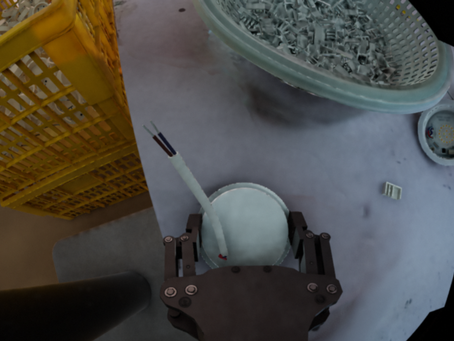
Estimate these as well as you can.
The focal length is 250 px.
Determine the displacement, expressed in the gripper frame, that brings the fingertips to the pale green basket at x=408, y=94. I need it in cm. Round it.
11 cm right, 10 cm up and 1 cm forward

Where do I need to move, side to side and up and down, to be pointing at the small white plastic component at x=396, y=191? I need it in cm. Round it.
15 cm right and 0 cm up

Along the approach direction, how far must the gripper still advance to reach the small white plastic component at x=396, y=191? I need it in cm. Round it.
4 cm

